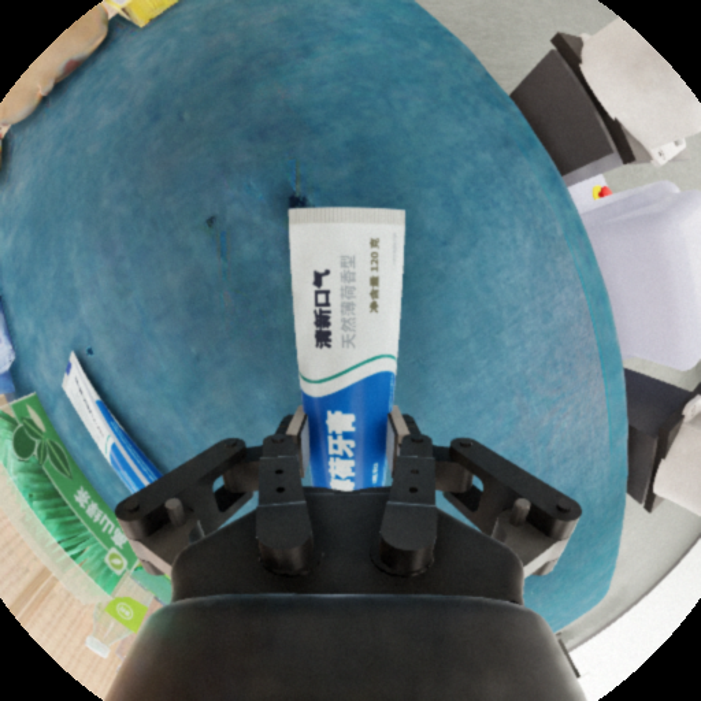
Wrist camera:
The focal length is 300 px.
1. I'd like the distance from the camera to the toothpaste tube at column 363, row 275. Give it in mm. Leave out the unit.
134
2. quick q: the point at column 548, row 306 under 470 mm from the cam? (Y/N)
Y
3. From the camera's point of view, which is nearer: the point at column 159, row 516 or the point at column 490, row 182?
point at column 159, row 516
